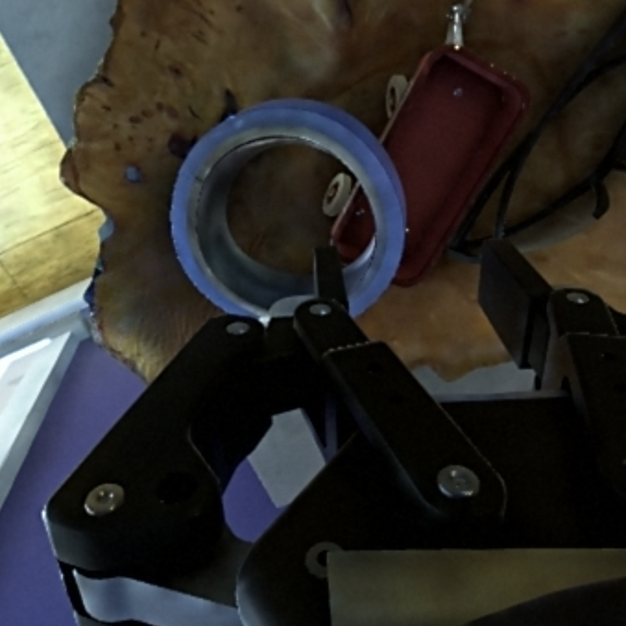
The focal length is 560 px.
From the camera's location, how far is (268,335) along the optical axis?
126 millimetres

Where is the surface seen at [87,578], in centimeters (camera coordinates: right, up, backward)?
(-3.1, -3.6, -7.9)

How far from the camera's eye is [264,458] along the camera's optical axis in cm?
36.8

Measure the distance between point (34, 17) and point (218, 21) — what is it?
0.087m

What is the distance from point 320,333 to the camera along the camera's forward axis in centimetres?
11.5

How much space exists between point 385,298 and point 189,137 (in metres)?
0.131

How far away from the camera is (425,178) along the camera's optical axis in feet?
0.831

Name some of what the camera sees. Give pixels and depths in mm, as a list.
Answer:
- blue tape roll [192,216]: 226 mm

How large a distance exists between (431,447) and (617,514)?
24 millimetres

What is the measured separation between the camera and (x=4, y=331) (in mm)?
1025

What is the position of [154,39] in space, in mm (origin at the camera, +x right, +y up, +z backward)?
(-60, 105, -206)

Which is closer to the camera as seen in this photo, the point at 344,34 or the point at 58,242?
the point at 344,34

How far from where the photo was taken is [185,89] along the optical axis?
0.222m

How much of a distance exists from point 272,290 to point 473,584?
0.636ft

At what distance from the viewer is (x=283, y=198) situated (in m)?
0.271

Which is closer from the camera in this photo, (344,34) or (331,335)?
(331,335)

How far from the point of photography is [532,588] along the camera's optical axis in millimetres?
66
